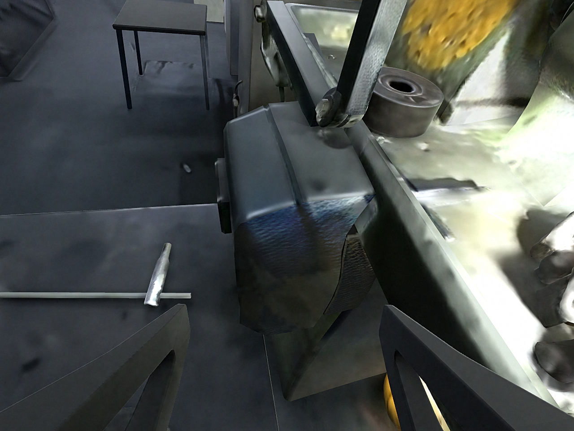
Between the spot at pixel (174, 20) and the spot at pixel (569, 292), what's closest to the camera? The spot at pixel (569, 292) is closer to the camera.
Depth to the spot at pixel (479, 118), please. About 0.370 m from the camera.
Let me know the depth of the spot at pixel (475, 110). 0.360 m or so.
